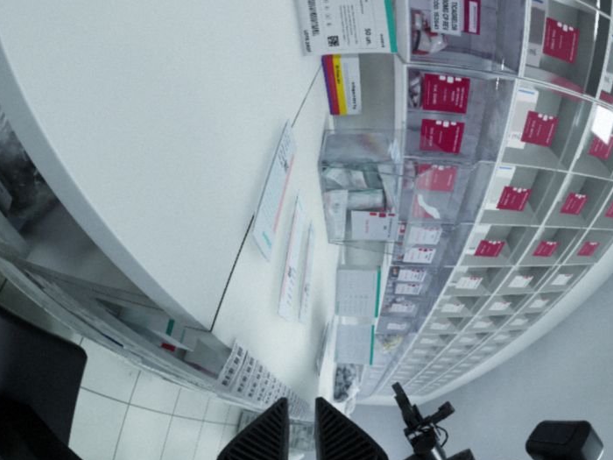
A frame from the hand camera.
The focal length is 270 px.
Note to self: check how much farther the small colorful medicine box @ (343, 88) is from the camera than the clear plastic bin @ (355, 170).
~4.4 inches

Tell me how far into the scene the wall bin @ (413, 327) sits, measured from the camera.
~46.6 inches

Depth to the flat rectangular medical packet @ (283, 295), please.
~8.6 inches

Can you estimate how far the wall bin @ (413, 327) is from the flat rectangular medical packet @ (283, 295)?
~46.6 inches

